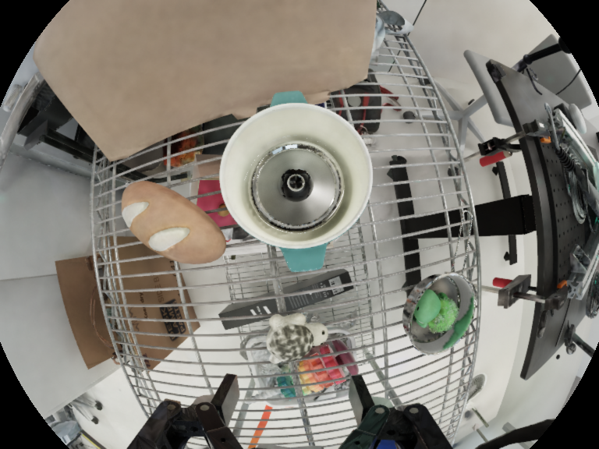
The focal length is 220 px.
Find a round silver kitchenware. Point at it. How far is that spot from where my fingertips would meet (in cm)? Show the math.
Where the fingertips would meet: at (294, 379), depth ≈ 13.8 cm
Round silver kitchenware: at (294, 205), depth ≈ 22.1 cm
Ahead = object depth − fingertip depth = 22.1 − 13.8 = 8.3 cm
Right of the fingertips ≈ -0.1 cm
Down from the fingertips ≈ -13.6 cm
Total distance = √(ahead² + right² + down²) = √(8.3² + (-0.1)² + (-13.6)²) = 15.9 cm
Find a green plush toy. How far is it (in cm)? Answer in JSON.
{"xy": [436, 308], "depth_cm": 18.7}
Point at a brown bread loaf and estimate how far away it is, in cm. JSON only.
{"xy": [180, 241], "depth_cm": 17.6}
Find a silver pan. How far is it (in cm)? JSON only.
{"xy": [454, 288], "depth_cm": 22.3}
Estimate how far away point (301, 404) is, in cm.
21.7
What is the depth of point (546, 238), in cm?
19.2
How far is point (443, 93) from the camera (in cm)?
89.1
